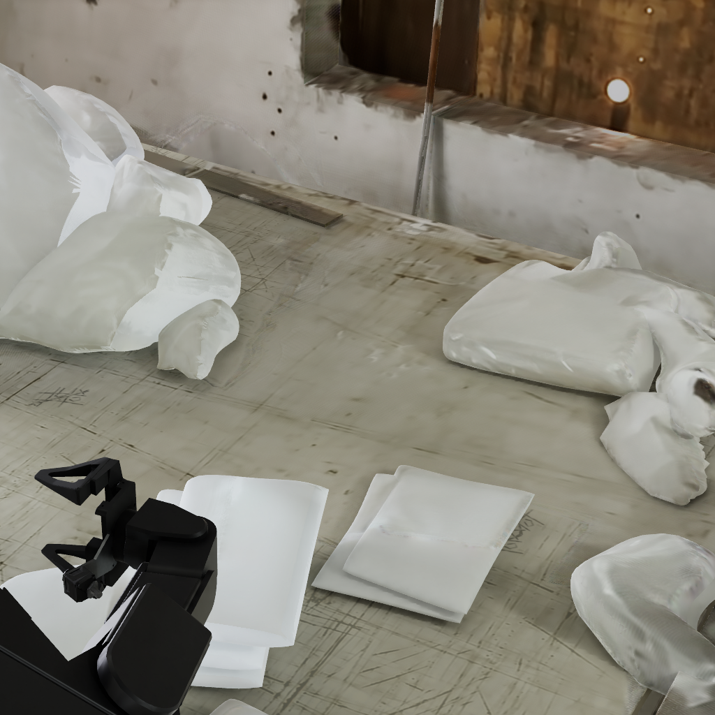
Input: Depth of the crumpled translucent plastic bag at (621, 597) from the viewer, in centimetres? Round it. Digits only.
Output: 194
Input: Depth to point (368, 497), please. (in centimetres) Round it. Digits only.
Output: 220
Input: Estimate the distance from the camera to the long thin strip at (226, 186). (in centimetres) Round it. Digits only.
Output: 318
